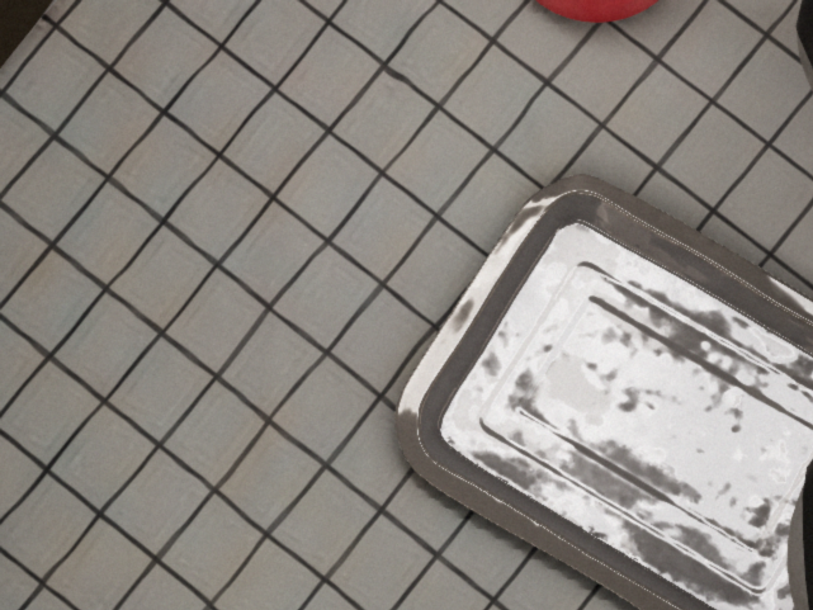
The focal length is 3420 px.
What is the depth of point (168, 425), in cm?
182.3
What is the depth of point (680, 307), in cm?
182.5
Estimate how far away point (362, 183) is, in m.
1.848
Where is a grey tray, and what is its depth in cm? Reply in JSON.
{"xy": [558, 417], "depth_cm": 181.4}
